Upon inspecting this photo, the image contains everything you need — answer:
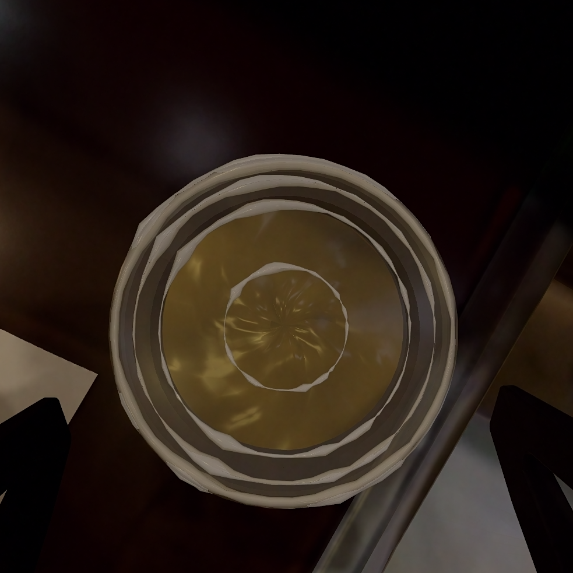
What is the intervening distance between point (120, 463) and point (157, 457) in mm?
15

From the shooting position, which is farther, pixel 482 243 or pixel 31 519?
pixel 482 243

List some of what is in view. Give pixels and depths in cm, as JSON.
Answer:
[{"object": "lidded plastic cup", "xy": [270, 158], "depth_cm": 11.5}]

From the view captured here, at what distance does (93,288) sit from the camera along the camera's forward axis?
19.7 centimetres

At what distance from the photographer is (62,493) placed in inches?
7.54

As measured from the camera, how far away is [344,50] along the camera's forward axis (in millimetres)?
207

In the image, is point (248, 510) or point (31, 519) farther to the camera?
point (248, 510)

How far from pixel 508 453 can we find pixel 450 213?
0.125 meters

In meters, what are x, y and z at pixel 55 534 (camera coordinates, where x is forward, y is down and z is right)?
(0.191, 0.101, -0.094)

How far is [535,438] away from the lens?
0.091 metres

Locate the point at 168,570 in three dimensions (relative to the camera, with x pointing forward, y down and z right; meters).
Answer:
(0.191, 0.116, -0.048)

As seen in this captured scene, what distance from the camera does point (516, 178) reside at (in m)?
0.205

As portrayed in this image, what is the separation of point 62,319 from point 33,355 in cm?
1.8

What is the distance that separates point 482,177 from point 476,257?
3.6 cm

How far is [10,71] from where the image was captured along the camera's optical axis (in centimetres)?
20.2

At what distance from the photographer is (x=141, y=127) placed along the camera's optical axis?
202 millimetres

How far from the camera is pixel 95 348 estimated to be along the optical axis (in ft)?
0.642
